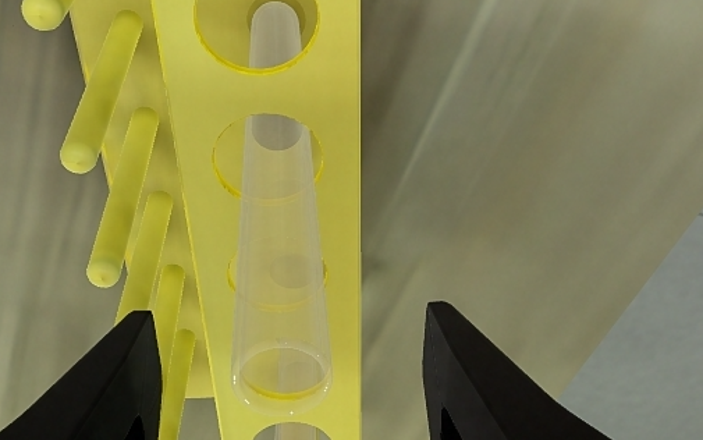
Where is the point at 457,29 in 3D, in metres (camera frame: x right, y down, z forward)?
(0.032, -0.058, 0.242)

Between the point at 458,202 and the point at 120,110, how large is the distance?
0.392 ft

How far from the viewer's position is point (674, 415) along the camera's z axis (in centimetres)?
153.7

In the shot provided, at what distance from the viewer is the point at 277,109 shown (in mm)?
156

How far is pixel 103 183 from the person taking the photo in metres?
0.268

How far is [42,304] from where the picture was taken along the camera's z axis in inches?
11.81

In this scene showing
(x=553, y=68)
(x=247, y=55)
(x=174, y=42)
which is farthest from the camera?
(x=553, y=68)

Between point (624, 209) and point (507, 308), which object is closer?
point (624, 209)

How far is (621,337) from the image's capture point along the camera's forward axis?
140.3cm

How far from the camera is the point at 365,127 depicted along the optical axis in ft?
0.855

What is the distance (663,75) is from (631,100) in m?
0.012

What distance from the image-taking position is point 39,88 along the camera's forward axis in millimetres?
245

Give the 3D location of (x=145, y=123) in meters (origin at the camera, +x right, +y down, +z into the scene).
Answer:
(-0.062, -0.029, 0.233)

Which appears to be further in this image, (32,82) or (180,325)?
(180,325)

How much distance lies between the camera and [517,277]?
30.4 cm

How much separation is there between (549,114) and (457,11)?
0.049 meters

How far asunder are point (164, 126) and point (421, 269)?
0.365ft
